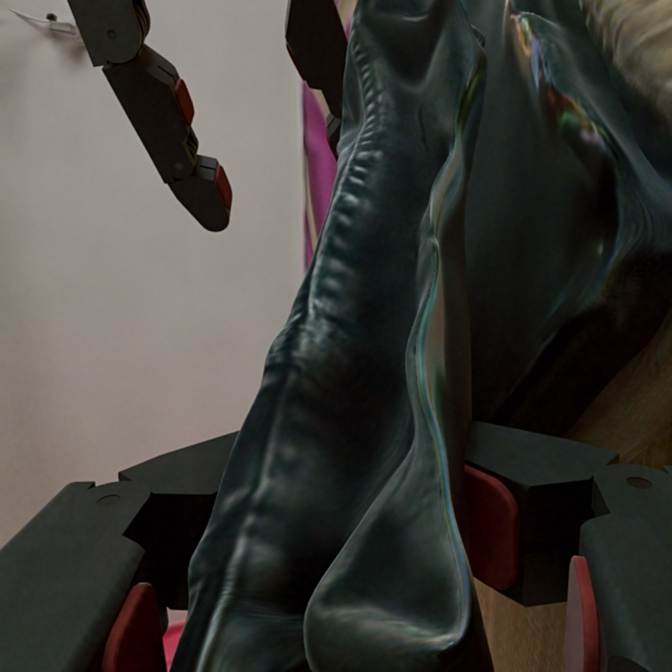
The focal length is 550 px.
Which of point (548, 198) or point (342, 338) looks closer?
point (342, 338)

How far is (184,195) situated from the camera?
438 mm

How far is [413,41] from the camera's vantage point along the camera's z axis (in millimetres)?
256

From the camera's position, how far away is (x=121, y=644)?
0.102 meters

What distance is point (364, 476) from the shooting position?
0.495ft

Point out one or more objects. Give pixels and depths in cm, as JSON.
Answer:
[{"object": "folded jeans", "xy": [309, 581], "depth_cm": 13.8}]

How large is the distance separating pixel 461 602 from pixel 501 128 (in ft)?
0.882

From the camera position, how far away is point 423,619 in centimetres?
10.9

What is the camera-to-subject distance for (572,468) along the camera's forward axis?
152 millimetres

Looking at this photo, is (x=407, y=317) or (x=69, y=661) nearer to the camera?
(x=69, y=661)

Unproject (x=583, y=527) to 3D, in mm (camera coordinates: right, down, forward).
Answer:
(56, 44, 124)

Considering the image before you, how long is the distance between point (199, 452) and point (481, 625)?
0.099m

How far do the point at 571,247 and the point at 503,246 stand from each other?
3.10 inches

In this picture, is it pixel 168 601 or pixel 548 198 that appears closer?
pixel 168 601

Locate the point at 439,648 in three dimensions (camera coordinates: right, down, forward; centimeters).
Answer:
(1.9, 5.8, 10.1)

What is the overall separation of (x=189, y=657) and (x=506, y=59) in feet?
0.969

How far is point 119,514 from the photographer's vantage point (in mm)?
138

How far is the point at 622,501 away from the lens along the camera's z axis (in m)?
0.132
